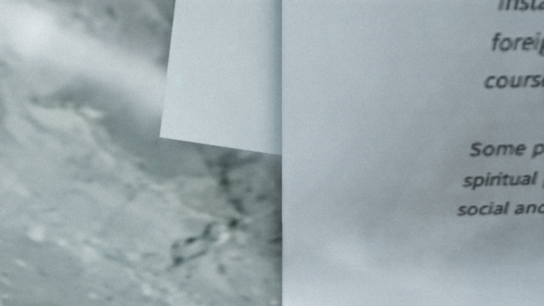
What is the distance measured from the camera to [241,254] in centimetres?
12.5

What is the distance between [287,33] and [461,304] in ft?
0.224

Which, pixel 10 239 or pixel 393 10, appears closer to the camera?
pixel 393 10

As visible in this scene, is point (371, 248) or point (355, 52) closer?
point (355, 52)

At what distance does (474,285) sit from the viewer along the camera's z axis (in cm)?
12.3

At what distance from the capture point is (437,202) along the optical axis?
11.1 centimetres

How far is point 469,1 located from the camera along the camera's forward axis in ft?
0.301

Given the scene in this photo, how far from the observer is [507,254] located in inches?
4.68

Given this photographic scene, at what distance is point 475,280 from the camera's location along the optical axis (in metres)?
0.122

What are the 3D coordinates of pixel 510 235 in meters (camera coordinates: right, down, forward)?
(0.044, 0.015, 0.116)

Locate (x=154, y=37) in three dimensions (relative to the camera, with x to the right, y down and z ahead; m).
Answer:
(-0.019, -0.018, 0.100)

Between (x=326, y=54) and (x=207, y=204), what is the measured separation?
0.039 m

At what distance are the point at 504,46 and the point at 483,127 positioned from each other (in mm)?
14

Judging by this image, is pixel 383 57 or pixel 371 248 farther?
pixel 371 248

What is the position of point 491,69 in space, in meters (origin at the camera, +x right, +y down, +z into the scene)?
(0.034, -0.013, 0.098)

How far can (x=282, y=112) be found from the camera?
101 mm

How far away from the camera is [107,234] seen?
0.397ft

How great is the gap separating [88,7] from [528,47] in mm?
68

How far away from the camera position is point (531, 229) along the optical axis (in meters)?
0.116

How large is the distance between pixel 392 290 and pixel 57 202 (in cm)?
6.7
